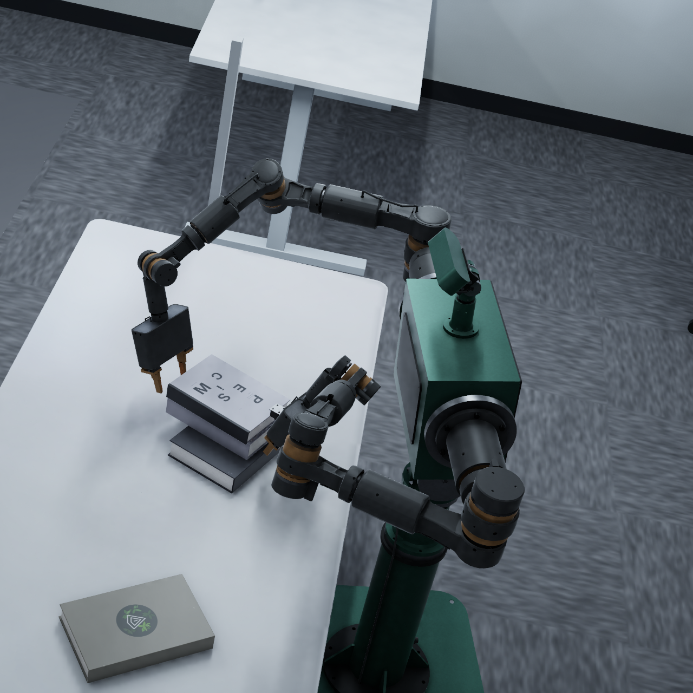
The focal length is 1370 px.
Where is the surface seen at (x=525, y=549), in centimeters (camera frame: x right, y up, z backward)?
(51.3, -58.3, -392.3)

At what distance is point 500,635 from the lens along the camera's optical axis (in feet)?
11.958

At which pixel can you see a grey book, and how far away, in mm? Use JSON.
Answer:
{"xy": [164, 625], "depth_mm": 2500}

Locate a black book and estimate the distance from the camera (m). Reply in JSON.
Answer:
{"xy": [216, 464], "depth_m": 2.855}

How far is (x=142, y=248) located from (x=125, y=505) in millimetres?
936

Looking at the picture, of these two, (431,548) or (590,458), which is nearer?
(431,548)

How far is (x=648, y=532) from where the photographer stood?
4080mm

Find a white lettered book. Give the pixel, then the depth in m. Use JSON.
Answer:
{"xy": [241, 414], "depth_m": 2.870}

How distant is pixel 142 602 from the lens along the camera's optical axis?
2.532 metres

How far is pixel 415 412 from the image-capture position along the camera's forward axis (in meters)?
2.534

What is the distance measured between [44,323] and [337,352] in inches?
27.43

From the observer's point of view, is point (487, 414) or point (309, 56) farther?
point (309, 56)

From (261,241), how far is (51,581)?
2463 mm

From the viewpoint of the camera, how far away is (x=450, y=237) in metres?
2.494

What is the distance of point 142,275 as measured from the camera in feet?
11.205

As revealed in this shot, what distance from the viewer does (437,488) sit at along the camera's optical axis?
8.892 feet

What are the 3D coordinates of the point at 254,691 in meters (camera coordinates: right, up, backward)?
(-0.165, -0.622, -2.463)

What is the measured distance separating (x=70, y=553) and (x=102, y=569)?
0.243ft

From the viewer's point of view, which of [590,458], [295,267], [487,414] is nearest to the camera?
[487,414]

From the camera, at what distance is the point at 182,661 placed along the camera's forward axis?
2486 mm
